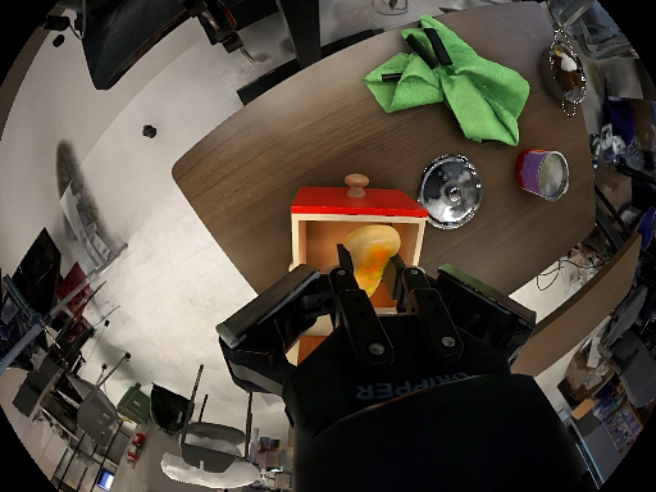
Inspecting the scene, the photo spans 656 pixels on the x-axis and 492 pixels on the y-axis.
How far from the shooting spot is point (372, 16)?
0.69 meters

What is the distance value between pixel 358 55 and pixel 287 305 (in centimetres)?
27.3

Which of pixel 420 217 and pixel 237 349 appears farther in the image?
pixel 420 217

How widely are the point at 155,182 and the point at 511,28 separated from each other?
4.327 feet

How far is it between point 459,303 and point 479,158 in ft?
0.80

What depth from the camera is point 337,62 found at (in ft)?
0.75

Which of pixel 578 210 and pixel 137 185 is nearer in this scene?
pixel 578 210

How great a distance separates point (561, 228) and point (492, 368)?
17.35 inches

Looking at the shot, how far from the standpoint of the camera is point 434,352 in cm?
7.2

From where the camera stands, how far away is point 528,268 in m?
0.34

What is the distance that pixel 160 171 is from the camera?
941 mm

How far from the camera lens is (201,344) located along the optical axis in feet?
4.47

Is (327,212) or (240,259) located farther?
(240,259)

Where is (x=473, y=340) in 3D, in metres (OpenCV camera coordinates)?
(0.056, 0.037, 0.082)

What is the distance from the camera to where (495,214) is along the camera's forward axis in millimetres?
301

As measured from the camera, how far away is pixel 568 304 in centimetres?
22.6

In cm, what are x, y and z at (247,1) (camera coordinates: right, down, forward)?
(-24.8, -75.6, 48.5)
